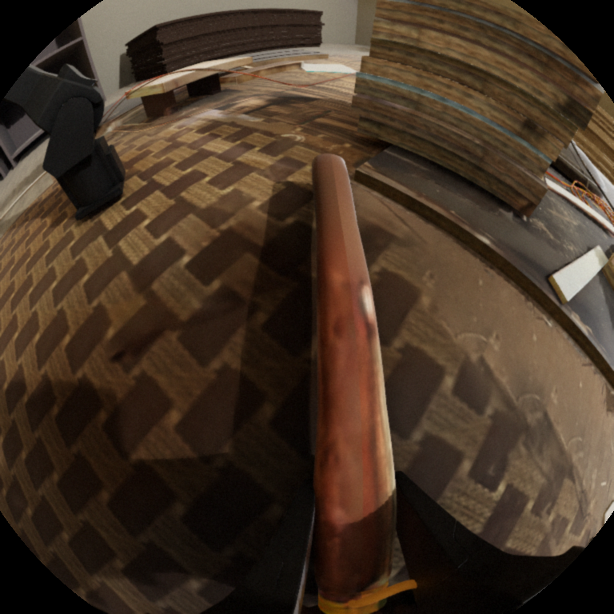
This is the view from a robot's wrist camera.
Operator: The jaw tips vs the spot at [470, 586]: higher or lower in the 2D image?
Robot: higher
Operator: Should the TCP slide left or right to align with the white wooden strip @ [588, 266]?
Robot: right
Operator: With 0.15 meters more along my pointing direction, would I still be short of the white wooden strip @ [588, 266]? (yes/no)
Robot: no
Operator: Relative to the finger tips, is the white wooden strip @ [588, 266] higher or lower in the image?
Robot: higher
